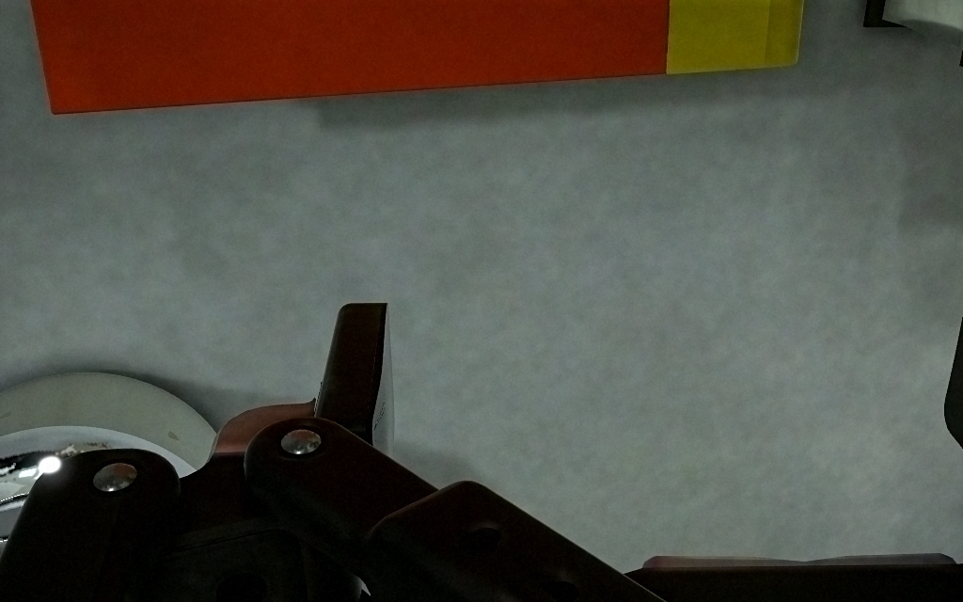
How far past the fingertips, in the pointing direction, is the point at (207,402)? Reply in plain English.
Something like 97 mm.
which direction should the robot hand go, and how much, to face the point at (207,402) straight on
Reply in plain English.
Move 102 mm to the left and 70 mm down.
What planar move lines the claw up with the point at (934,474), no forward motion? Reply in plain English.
About 123 mm to the right and 122 mm down.
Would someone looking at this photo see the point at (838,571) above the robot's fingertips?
No.
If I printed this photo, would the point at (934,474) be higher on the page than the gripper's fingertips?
No.
